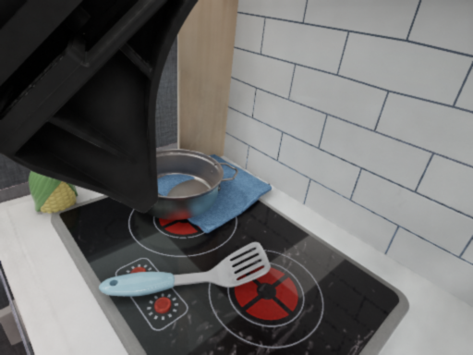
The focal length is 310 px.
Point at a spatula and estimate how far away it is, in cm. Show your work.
Pixel: (130, 280)
Edge pixels: (118, 295), (267, 258)
Span in the image = sqrt((267 - 118)**2 + (295 - 258)**2) = 154 px
True span ~ 11.6 cm
Depth = focal length * true span / span in the image = 310 * 11.6 / 154 = 23.4 cm
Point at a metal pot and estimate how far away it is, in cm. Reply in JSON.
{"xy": [179, 201], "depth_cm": 28.7}
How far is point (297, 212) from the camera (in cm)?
34.7
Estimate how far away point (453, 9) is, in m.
0.210
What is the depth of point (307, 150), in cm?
33.5
